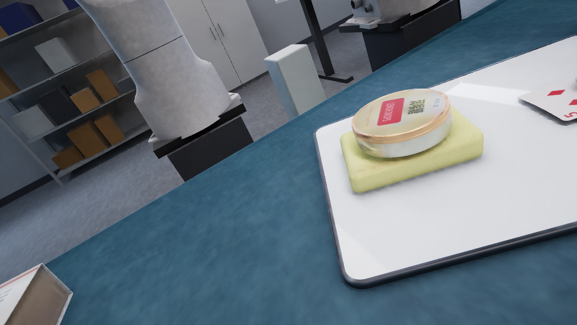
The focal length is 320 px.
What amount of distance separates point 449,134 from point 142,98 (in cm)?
47.1

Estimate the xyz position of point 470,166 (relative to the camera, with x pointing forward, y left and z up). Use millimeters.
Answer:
(227, -131, -3)

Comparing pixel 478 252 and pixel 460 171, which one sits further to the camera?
pixel 460 171

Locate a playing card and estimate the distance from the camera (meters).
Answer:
(546, 100), 0.247 meters

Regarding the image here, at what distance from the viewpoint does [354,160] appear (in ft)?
0.826

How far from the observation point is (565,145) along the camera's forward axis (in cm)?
20.9

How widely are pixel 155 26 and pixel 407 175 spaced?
1.406 ft

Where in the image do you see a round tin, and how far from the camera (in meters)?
(404, 149), 0.223 meters

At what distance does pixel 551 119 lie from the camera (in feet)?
0.768

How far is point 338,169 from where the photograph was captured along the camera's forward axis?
0.944 ft

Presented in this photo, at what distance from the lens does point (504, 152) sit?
0.226m

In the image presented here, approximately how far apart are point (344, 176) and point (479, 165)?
0.102 metres

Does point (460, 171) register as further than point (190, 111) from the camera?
No

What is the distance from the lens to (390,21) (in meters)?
0.620

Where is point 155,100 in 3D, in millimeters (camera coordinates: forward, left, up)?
(515, 218, 102)

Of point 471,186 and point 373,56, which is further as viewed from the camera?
point 373,56

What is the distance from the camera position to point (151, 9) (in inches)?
18.34

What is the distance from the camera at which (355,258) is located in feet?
0.656

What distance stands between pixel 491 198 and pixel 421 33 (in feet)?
1.762
